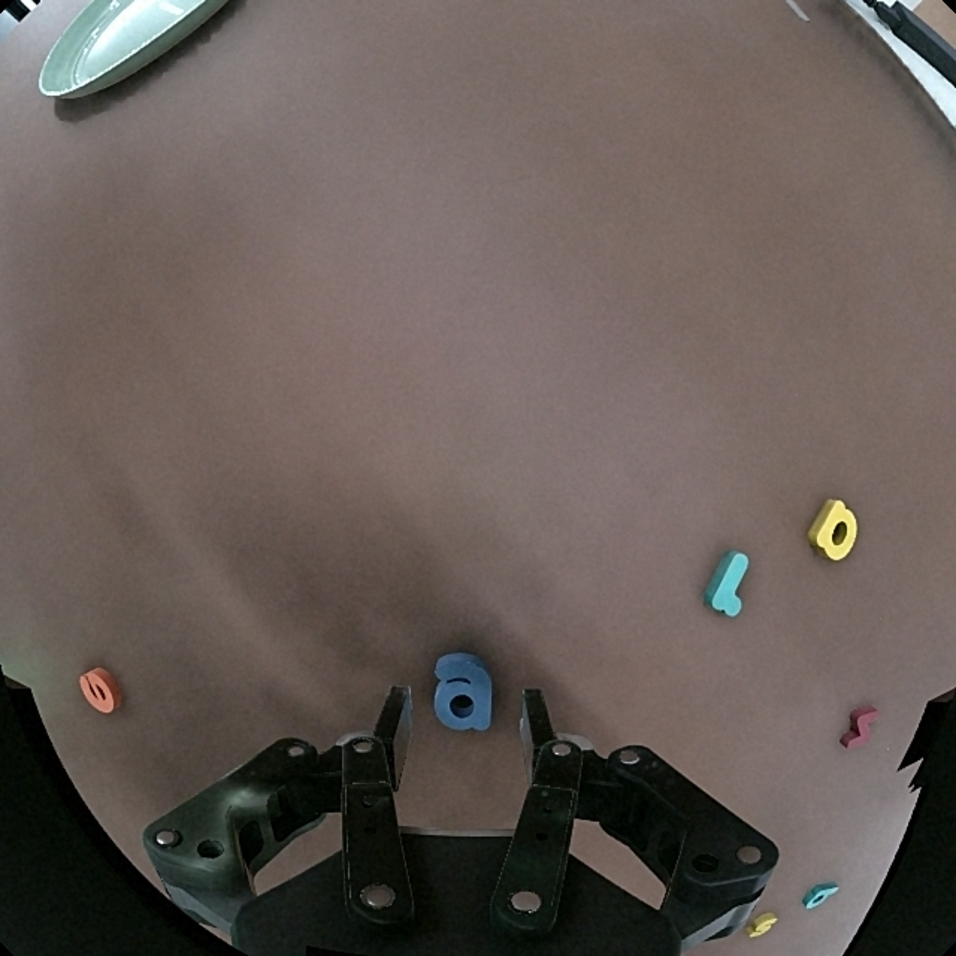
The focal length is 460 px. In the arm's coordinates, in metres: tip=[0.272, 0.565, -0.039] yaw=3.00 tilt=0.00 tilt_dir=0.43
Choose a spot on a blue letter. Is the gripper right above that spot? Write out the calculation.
Blue letter: at (451, 672)
Going straight down, the gripper lands at: (470, 692)
Offset right in the picture ≈ -0.007 m
Offset up in the picture ≈ 0.010 m
Picture right, in the arm's axes = (cos(yaw), sin(yaw)) = (cos(3.00), sin(3.00)) = (-0.990, 0.141)
Picture up, in the arm's axes = (-sin(yaw), cos(yaw)) = (-0.141, -0.990)
Move = offset right × picture right + offset up × picture up = -0.007 × (-0.990, 0.141) + 0.010 × (-0.141, -0.990) = (0.006, -0.011) m
New position = tip + move = (0.272, 0.565) + (0.006, -0.011) = (0.278, 0.554) m
Distance to move = √(0.006² + (-0.011)²) = 0.013 m
Lined up (within 0.02 m)? 0.013 < 0.02, so yes
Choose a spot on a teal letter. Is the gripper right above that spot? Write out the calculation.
Teal letter: at (731, 605)
Going straight down, the gripper lands at: (470, 692)
Offset right in the picture ≈ 0.110 m
Offset up in the picture ≈ 0.033 m
Picture right, in the arm's axes = (cos(yaw), sin(yaw)) = (cos(3.00), sin(3.00)) = (-0.990, 0.141)
Picture up, in the arm's axes = (-sin(yaw), cos(yaw)) = (-0.141, -0.990)
Move = offset right × picture right + offset up × picture up = 0.110 × (-0.990, 0.141) + 0.033 × (-0.141, -0.990) = (-0.114, -0.017) m
New position = tip + move = (0.272, 0.565) + (-0.114, -0.017) = (0.158, 0.548) m
Distance to move = √((-0.114)² + (-0.017)²) = 0.115 m
Lined up (within 0.02 m)? 0.115 ≥ 0.02, so no
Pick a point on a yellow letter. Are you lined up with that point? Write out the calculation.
Yellow letter: at (837, 511)
Going straight down, the gripper lands at: (470, 692)
Offset right in the picture ≈ 0.170 m
Offset up in the picture ≈ 0.072 m
Picture right, in the arm's axes = (cos(yaw), sin(yaw)) = (cos(3.00), sin(3.00)) = (-0.990, 0.141)
Picture up, in the arm's axes = (-sin(yaw), cos(yaw)) = (-0.141, -0.990)
Move = offset right × picture right + offset up × picture up = 0.170 × (-0.990, 0.141) + 0.072 × (-0.141, -0.990) = (-0.178, -0.047) m
New position = tip + move = (0.272, 0.565) + (-0.178, -0.047) = (0.094, 0.518) m
Distance to move = √((-0.178)² + (-0.047)²) = 0.184 m
Lined up (within 0.02 m)? 0.184 ≥ 0.02, so no
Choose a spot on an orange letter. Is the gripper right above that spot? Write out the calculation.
Orange letter: at (108, 690)
Going straight down, the gripper lands at: (470, 692)
Offset right in the picture ≈ -0.198 m
Offset up in the picture ≈ -0.029 m
Picture right, in the arm's axes = (cos(yaw), sin(yaw)) = (cos(3.00), sin(3.00)) = (-0.990, 0.141)
Picture up, in the arm's axes = (-sin(yaw), cos(yaw)) = (-0.141, -0.990)
Move = offset right × picture right + offset up × picture up = -0.198 × (-0.990, 0.141) + (-0.029) × (-0.141, -0.990) = (0.200, 0.001) m
New position = tip + move = (0.272, 0.565) + (0.200, 0.001) = (0.472, 0.566) m
Distance to move = √(0.200² + 0.001²) = 0.200 m
Lined up (within 0.02 m)? 0.200 ≥ 0.02, so no
